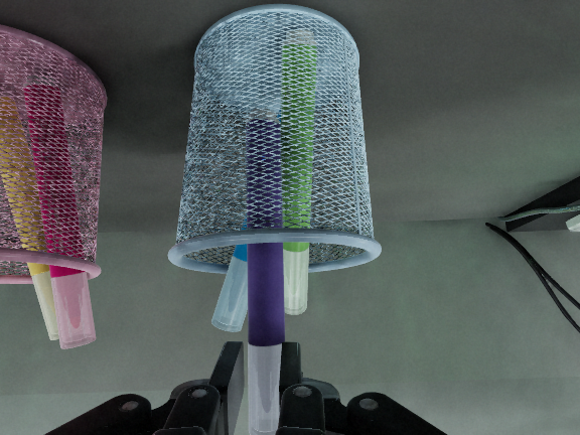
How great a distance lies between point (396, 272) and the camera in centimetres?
51.2

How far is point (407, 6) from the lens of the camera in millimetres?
162

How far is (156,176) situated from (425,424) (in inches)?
11.48

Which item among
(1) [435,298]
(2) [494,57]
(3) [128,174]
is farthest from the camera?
(1) [435,298]

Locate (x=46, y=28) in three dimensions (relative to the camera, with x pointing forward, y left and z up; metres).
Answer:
(0.166, 0.105, 0.081)

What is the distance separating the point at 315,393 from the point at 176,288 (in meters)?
0.43

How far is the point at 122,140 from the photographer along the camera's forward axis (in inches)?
10.47

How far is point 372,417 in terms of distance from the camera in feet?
0.33

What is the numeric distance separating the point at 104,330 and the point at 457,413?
45.3 centimetres

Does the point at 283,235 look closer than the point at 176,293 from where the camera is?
Yes

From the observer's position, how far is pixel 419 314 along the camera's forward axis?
498mm

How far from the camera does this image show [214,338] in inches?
19.42

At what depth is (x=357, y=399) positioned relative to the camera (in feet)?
0.35

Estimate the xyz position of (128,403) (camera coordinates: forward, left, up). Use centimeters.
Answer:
(10.7, 4.5, -5.2)

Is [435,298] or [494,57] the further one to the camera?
[435,298]

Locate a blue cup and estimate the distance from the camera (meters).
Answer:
(239, 79), 0.199 meters

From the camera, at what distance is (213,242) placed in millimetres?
129

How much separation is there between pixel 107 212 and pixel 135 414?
1.207 ft

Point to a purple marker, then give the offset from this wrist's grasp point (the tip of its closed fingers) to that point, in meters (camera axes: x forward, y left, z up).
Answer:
(262, 260), offset (-0.004, 0.001, 0.045)
